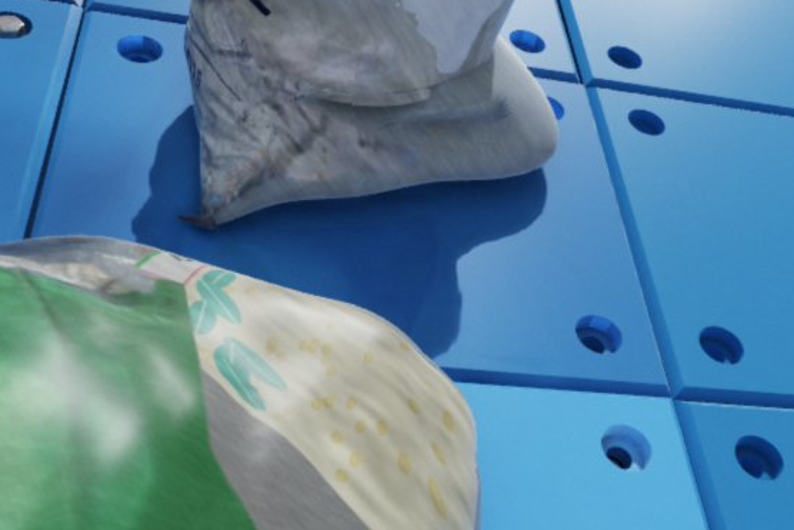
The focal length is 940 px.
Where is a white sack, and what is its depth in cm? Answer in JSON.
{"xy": [363, 73], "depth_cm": 73.5}
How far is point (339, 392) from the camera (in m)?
0.506
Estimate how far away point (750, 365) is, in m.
0.786
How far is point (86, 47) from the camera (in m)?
0.842
